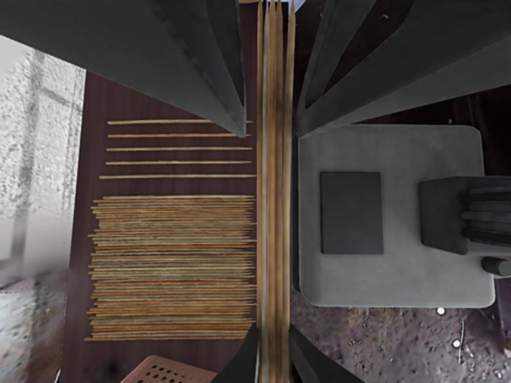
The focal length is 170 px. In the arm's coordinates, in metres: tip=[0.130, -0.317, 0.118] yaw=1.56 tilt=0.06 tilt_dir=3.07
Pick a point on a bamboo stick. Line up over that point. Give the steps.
Bamboo stick: pixel (219, 289)
Where the gripper would land: (260, 251)
Gap right in the image: about -0.059 m
Gap up in the image: about -0.052 m
Image right, in the arm's axes = (cos(yaw), sin(yaw)) = (cos(1.56), sin(1.56)) = (0.011, 1.000)
Image up, in the arm's axes = (-sin(yaw), cos(yaw)) = (-1.000, 0.011)
Move = gap right * image right + gap up * image up = -0.059 * (0.011, 1.000) + (-0.052) * (-1.000, 0.011) = (0.051, -0.060) m
Target = tip + move = (0.130, -0.317) + (0.051, -0.060) = (0.181, -0.377) m
Distance to move = sqrt(0.051^2 + (-0.060)^2) = 0.079 m
Already lined up (within 0.02 m)? 0.079 >= 0.02, so no
